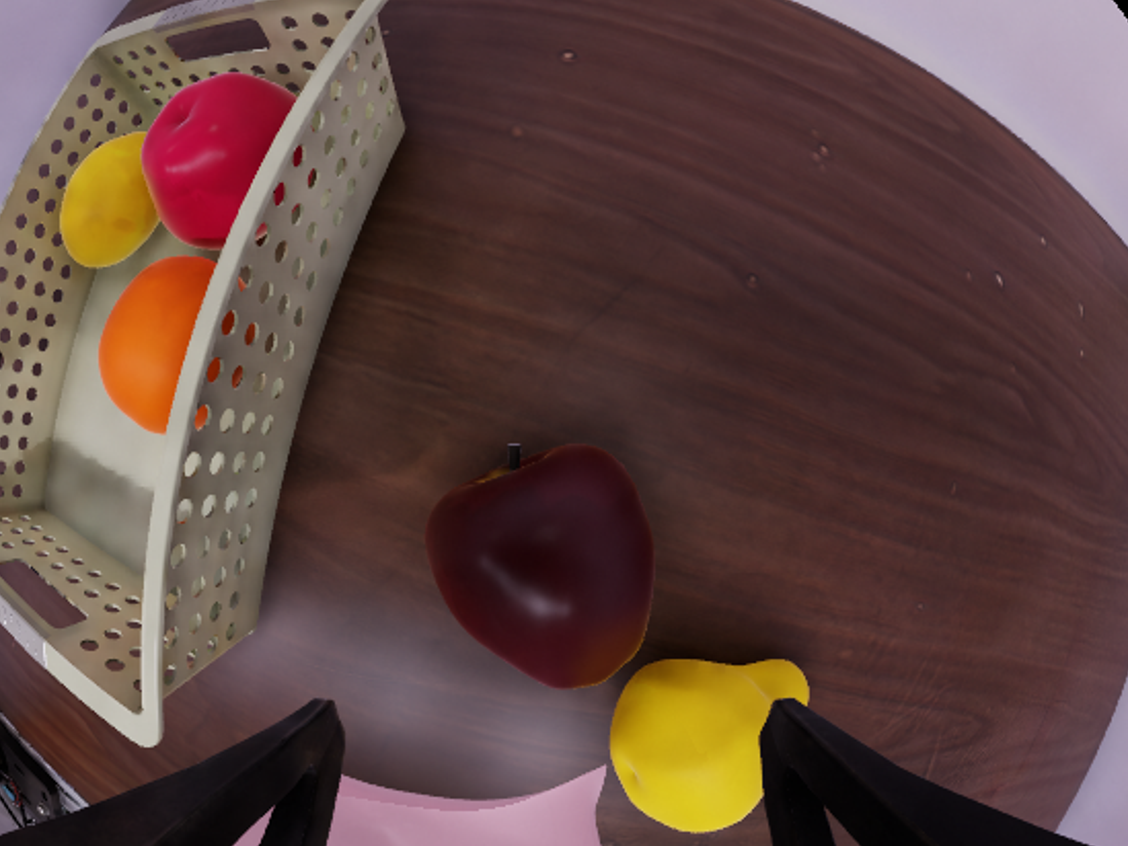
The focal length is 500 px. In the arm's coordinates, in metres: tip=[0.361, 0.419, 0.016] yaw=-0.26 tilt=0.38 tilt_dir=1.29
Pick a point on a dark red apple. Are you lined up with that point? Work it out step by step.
Dark red apple: at (559, 524)
Going straight down, the gripper lands at: (550, 662)
Error right in the image ≈ 0.003 m
Error up in the image ≈ 0.041 m
Image right, in the arm's axes = (cos(yaw), sin(yaw)) = (cos(-0.26), sin(-0.26)) = (0.966, -0.257)
Image up, in the arm's axes = (-sin(yaw), cos(yaw)) = (0.257, 0.966)
Move = error right × image right + error up × image up = 0.003 × (0.966, -0.257) + 0.041 × (0.257, 0.966) = (0.013, 0.039) m
Goal = tip + move = (0.361, 0.419) + (0.013, 0.039) = (0.374, 0.458) m
Length of the move = √(0.013² + 0.039²) = 0.041 m
Lined up (within 0.02 m)? 0.041 ≥ 0.02, so no
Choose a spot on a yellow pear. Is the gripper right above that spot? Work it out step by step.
Yellow pear: at (685, 768)
Going straight down, the gripper lands at: (550, 662)
Error right in the image ≈ 0.041 m
Error up in the image ≈ -0.039 m
Image right, in the arm's axes = (cos(yaw), sin(yaw)) = (cos(-0.26), sin(-0.26)) = (0.966, -0.257)
Image up, in the arm's axes = (-sin(yaw), cos(yaw)) = (0.257, 0.966)
Move = error right × image right + error up × image up = 0.041 × (0.966, -0.257) + (-0.039) × (0.257, 0.966) = (0.030, -0.048) m
Goal = tip + move = (0.361, 0.419) + (0.030, -0.048) = (0.391, 0.371) m
Length of the move = √(0.030² + (-0.048)²) = 0.057 m
Lined up (within 0.02 m)? 0.057 ≥ 0.02, so no
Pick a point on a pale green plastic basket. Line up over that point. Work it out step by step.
Pale green plastic basket: at (183, 541)
Going straight down, the gripper lands at: (550, 662)
Error right in the image ≈ -0.117 m
Error up in the image ≈ 0.030 m
Image right, in the arm's axes = (cos(yaw), sin(yaw)) = (cos(-0.26), sin(-0.26)) = (0.966, -0.257)
Image up, in the arm's axes = (-sin(yaw), cos(yaw)) = (0.257, 0.966)
Move = error right × image right + error up × image up = -0.117 × (0.966, -0.257) + 0.030 × (0.257, 0.966) = (-0.105, 0.059) m
Goal = tip + move = (0.361, 0.419) + (-0.105, 0.059) = (0.256, 0.478) m
Length of the move = √((-0.105)² + 0.059²) = 0.120 m
Lined up already (within 0.02 m)? 0.120 ≥ 0.02, so no
